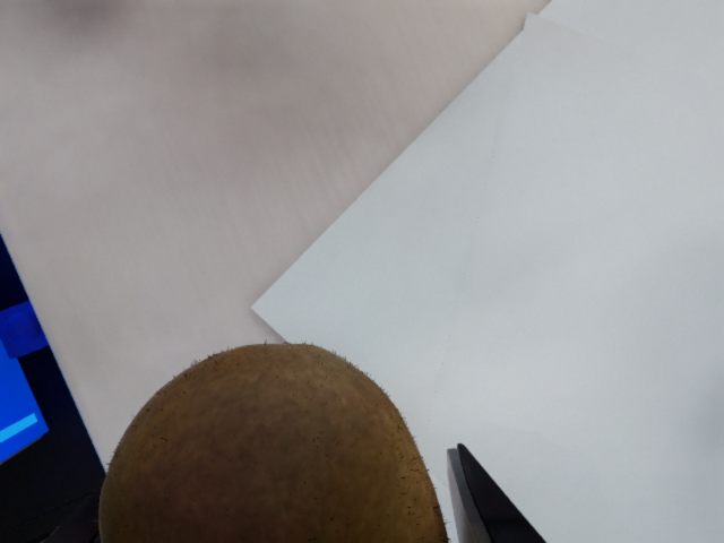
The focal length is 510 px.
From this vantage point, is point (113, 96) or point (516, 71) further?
point (516, 71)

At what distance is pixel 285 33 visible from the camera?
171mm

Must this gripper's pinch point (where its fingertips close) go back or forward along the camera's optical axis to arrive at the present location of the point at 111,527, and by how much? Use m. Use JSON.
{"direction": "back", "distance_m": 0.030}

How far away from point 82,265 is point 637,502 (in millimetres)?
207

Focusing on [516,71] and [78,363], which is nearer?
[78,363]

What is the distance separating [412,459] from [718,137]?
187mm

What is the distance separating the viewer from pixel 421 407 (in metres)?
0.173

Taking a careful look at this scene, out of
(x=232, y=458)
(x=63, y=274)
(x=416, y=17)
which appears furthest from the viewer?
(x=416, y=17)

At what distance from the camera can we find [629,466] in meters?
0.186

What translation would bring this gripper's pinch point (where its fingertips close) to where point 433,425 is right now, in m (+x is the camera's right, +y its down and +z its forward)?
(0.039, 0.009, 0.070)

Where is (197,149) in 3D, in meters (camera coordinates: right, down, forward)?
(-0.053, -0.039, 0.165)

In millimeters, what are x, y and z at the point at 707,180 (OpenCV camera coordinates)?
(130, -34, 193)

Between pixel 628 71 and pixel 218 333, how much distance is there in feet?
0.568

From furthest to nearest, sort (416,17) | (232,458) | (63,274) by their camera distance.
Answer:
(416,17) > (63,274) > (232,458)

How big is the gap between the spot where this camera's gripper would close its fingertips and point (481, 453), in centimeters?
9.3

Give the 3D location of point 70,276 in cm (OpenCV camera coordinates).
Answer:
(-9.0, 0.2, 15.8)

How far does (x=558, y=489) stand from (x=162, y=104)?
0.187 meters

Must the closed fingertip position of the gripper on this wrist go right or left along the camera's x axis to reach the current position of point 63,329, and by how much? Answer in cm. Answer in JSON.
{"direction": "left", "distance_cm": 7.7}

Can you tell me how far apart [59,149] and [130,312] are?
0.180 ft

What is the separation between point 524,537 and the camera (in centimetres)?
8.0

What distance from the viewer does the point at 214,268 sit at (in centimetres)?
16.5

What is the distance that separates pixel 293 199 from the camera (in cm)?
17.0

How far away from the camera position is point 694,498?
0.190 metres

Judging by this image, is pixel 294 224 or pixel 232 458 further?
pixel 294 224

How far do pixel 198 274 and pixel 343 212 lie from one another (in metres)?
0.051

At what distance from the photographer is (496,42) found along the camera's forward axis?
0.599 feet

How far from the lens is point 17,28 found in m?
0.157
